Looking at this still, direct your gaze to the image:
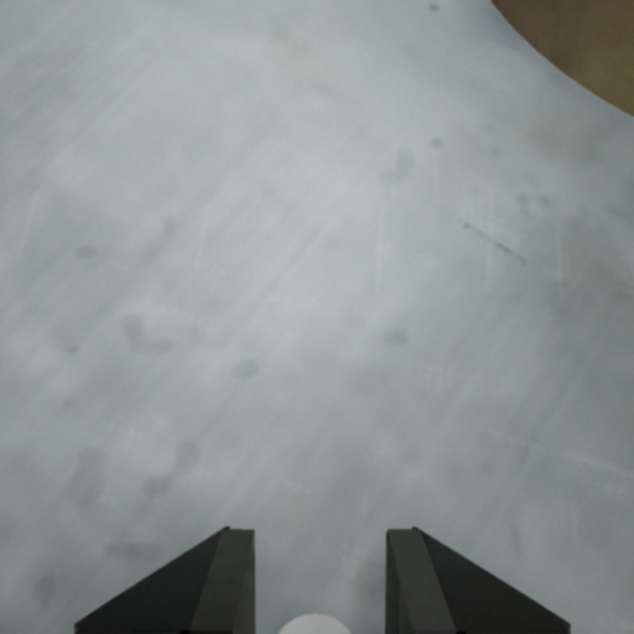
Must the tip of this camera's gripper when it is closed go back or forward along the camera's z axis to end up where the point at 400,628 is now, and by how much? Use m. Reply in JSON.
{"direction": "back", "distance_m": 0.022}

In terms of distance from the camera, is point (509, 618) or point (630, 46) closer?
point (509, 618)

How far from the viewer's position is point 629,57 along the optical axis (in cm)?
19.5

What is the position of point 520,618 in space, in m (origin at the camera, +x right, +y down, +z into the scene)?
(0.029, 0.043, 0.105)

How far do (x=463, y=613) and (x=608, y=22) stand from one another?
158mm

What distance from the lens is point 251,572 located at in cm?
13.1

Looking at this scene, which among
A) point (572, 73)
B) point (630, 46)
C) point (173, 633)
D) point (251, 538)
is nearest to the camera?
point (173, 633)

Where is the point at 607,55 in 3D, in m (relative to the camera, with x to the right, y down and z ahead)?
(0.079, -0.071, 0.199)

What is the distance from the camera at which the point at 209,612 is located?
10.6cm

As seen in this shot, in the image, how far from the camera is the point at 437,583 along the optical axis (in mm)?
115

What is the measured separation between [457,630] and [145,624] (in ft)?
0.144

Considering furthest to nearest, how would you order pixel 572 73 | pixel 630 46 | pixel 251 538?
pixel 572 73
pixel 630 46
pixel 251 538

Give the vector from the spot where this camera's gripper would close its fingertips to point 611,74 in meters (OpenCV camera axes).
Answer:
(0.081, -0.120, 0.065)

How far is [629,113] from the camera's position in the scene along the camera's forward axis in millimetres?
208

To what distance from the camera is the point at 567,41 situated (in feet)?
0.678

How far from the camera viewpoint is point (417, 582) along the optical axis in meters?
0.115

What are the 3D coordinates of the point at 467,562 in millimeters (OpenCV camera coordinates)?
(25, 42, 124)

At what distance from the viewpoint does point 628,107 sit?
20.7 cm

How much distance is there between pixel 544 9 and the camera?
207mm

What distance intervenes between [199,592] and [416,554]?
0.123ft

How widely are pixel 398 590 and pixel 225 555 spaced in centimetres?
3.0

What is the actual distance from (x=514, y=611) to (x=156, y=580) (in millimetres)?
56

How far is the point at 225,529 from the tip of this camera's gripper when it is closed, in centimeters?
2.2

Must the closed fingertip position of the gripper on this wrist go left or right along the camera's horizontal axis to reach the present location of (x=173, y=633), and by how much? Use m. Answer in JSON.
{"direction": "left", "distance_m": 0.021}

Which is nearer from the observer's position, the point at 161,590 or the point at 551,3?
the point at 161,590

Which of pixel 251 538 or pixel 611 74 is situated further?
pixel 611 74

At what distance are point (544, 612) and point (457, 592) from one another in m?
0.013
